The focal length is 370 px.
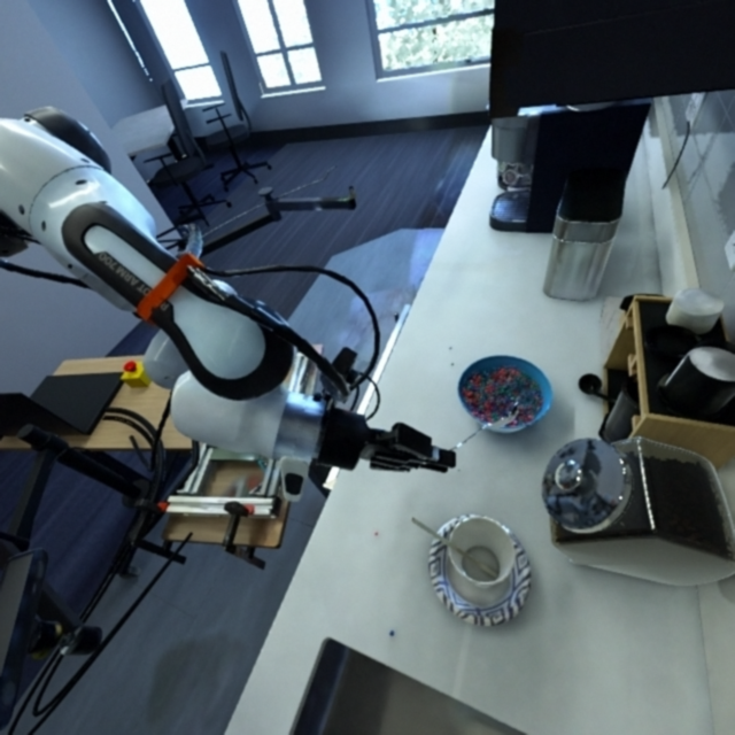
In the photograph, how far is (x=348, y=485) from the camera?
73.2 centimetres

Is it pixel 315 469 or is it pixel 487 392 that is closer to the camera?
pixel 487 392

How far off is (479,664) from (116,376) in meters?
1.323

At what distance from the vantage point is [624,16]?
7.59 inches

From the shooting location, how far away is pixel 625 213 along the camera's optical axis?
3.606 feet

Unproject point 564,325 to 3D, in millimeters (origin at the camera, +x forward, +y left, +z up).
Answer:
(876, -469, 100)

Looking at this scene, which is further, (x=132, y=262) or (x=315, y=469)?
(x=315, y=469)

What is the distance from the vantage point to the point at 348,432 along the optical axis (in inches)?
17.36

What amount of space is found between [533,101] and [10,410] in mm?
1404

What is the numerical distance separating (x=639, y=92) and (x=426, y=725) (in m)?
0.849

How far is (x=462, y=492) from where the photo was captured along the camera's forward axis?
678 mm

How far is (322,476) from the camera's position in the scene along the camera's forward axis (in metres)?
1.156

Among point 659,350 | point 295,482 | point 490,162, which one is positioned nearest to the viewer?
point 295,482

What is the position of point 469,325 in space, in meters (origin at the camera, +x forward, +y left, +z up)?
(0.939, -0.260, 0.107)

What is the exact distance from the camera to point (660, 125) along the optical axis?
1.182 metres

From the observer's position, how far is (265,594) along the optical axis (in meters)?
1.436

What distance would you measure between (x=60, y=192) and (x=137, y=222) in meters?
0.085
